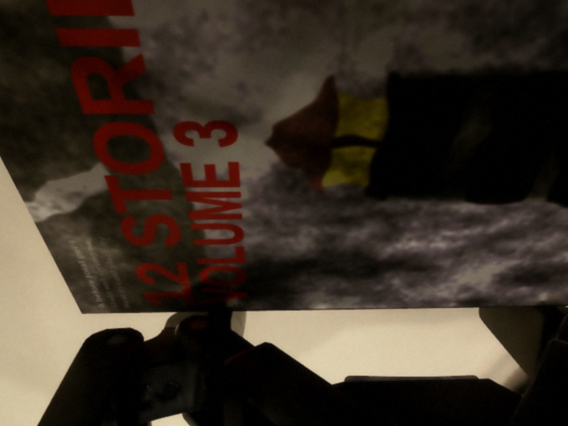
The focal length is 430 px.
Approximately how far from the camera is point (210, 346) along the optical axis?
0.10 meters

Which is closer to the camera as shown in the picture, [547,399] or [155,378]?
[547,399]

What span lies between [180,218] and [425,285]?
2.62 inches

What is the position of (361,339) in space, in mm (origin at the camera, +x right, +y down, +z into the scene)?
(35, 56, 190)

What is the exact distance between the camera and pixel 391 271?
110 mm

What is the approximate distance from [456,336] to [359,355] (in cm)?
4.4

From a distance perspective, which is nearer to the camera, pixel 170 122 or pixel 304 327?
pixel 170 122

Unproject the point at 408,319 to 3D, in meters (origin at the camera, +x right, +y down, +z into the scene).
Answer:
(0.052, 0.045, 0.180)

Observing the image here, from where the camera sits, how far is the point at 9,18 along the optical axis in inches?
2.62

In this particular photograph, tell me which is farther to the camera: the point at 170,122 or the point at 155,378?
the point at 155,378

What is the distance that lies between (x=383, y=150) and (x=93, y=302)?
0.283 ft

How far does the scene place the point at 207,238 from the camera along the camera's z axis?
0.331 feet

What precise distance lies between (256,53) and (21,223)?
0.11m

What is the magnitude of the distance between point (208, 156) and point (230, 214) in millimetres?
16

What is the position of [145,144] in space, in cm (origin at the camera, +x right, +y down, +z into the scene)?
(-2.6, -1.3, 8.3)

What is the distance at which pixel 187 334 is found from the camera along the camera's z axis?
10.5 centimetres

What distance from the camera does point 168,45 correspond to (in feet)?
0.23

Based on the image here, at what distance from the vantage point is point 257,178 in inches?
3.49

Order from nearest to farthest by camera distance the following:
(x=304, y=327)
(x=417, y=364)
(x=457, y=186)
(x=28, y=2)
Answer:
(x=28, y=2)
(x=457, y=186)
(x=304, y=327)
(x=417, y=364)

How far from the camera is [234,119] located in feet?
0.26

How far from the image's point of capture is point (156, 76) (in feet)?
0.24

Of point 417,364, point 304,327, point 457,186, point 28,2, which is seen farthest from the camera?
point 417,364

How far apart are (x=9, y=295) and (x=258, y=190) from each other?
0.13 m
